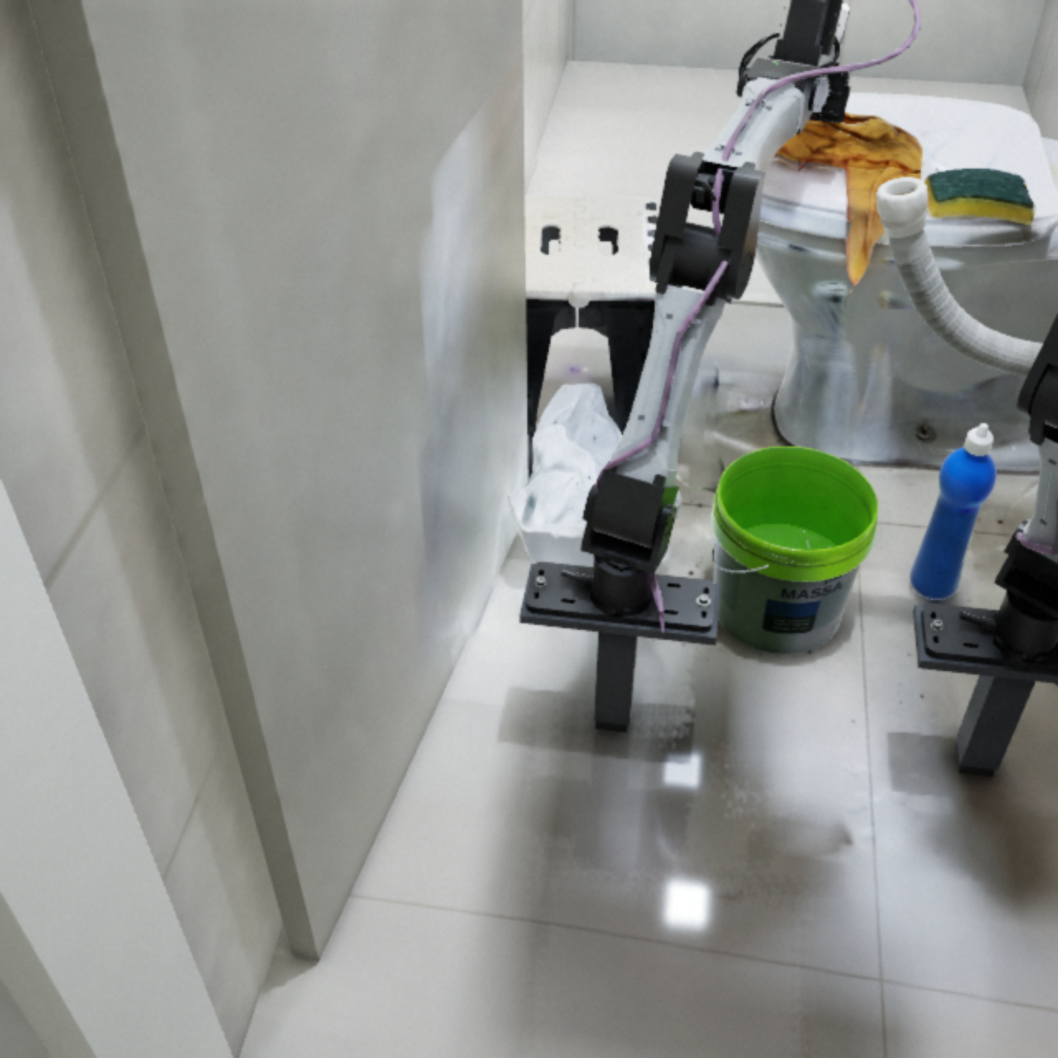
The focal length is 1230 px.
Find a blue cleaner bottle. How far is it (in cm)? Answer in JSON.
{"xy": [964, 503], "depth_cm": 147.0}
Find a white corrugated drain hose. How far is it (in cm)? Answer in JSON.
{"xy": [895, 204], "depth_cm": 118.4}
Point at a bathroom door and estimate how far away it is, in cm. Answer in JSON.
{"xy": [352, 467], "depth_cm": 107.2}
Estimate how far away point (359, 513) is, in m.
1.11
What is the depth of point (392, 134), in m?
1.01
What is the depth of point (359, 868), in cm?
131.6
